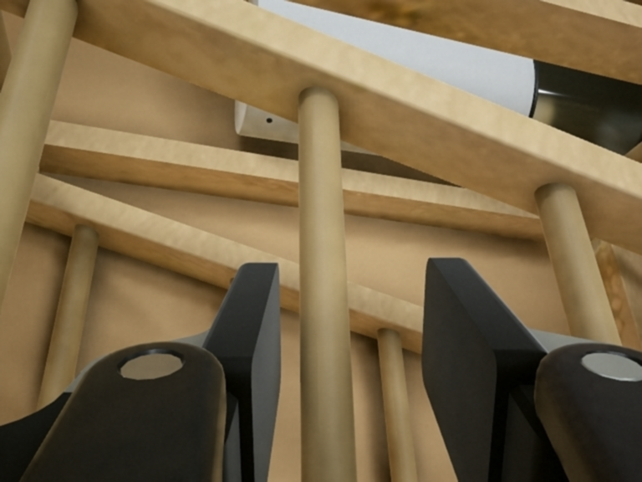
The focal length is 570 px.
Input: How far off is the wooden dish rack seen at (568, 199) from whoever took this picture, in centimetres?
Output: It's roughly 12.1 cm from the lens.
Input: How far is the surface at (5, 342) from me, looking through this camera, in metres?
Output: I'd say 0.177 m.
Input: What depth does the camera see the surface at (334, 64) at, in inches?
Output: It's roughly 4.4 in from the lens.
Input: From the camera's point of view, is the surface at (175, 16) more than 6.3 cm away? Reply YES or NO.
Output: YES
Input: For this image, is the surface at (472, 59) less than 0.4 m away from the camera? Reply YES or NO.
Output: YES
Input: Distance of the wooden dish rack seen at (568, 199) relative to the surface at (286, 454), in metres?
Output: roughly 0.121 m
